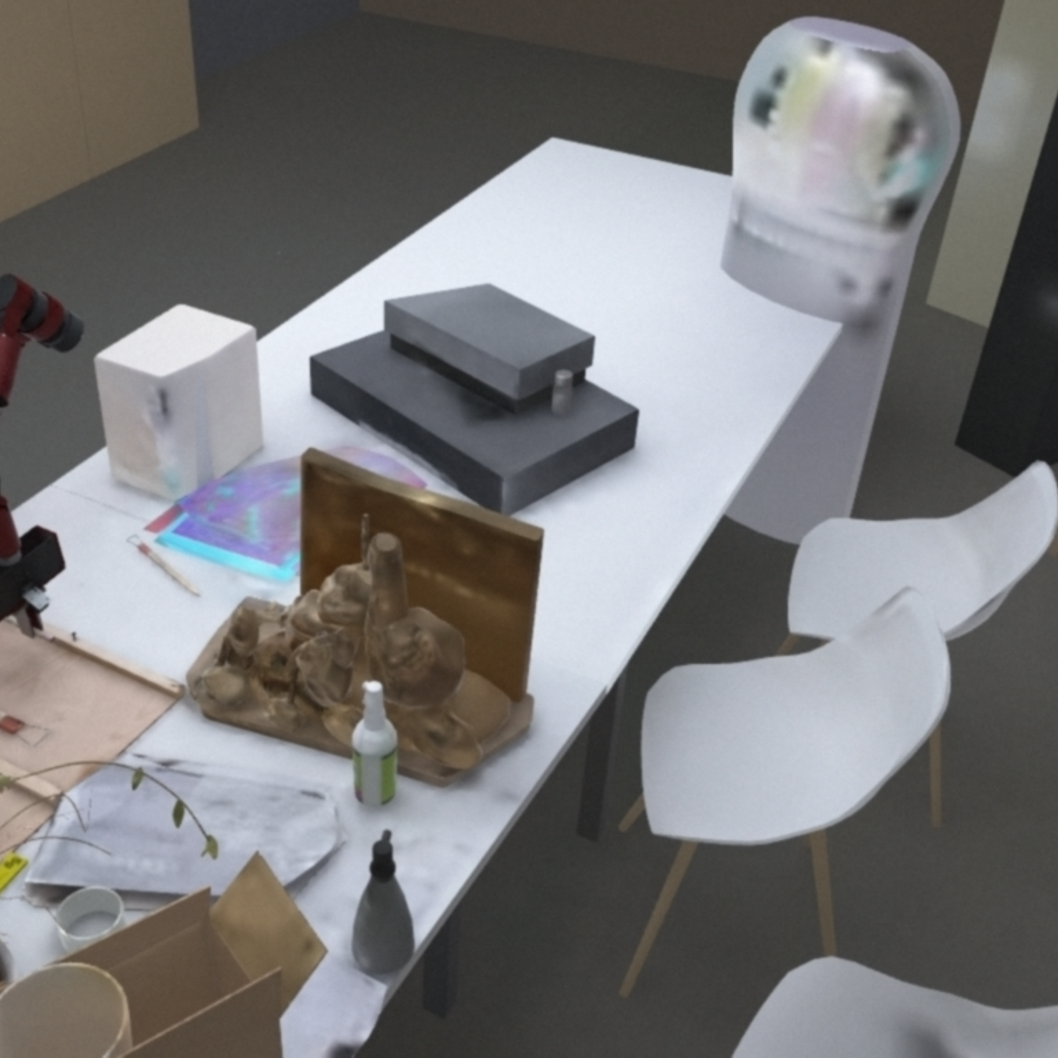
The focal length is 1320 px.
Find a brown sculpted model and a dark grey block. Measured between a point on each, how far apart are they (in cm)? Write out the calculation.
Brown sculpted model: at (456, 695), depth ≈ 201.8 cm
Dark grey block: at (444, 430), depth ≈ 263.4 cm
Gap in the image plane ≈ 45.4 cm
Depth gap = 263.4 - 201.8 = 61.6 cm
Total distance = √(gap in the image plane² + depth gap²) = √(45.4² + 61.6²) = 76.5 cm
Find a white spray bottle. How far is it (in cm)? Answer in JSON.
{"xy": [371, 768], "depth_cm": 189.0}
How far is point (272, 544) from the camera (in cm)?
241.8
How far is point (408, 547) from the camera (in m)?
2.025
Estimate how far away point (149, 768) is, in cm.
196.5
